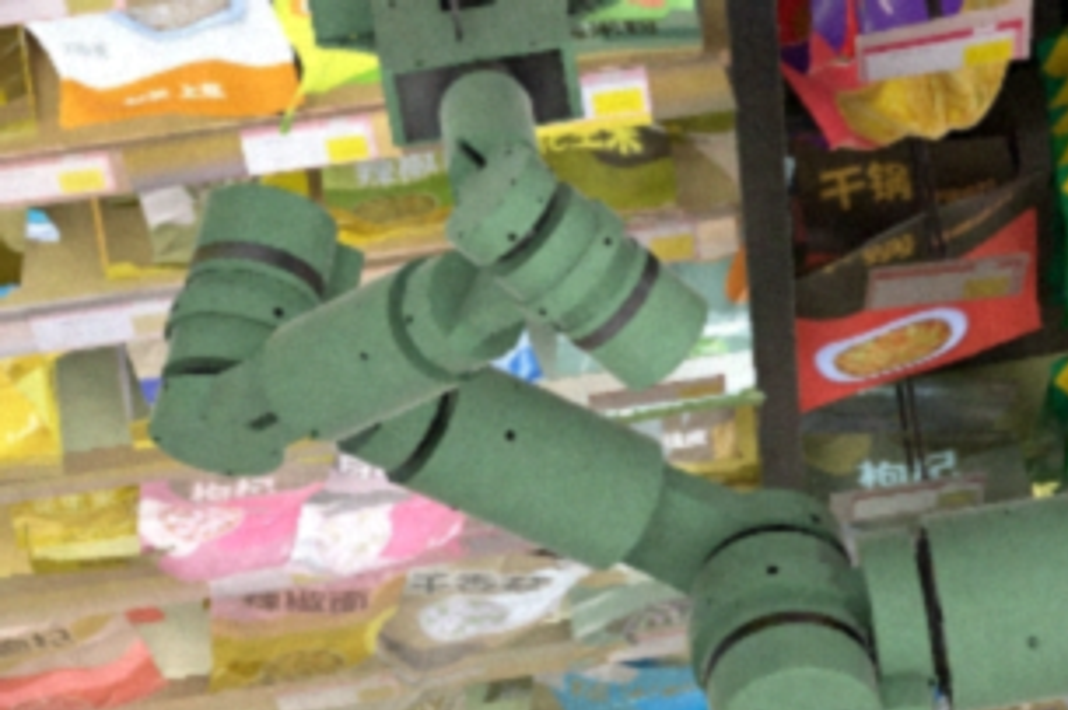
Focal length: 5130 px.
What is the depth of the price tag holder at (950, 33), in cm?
294.4
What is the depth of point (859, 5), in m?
3.023
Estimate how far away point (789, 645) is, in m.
2.613
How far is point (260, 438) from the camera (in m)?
2.531
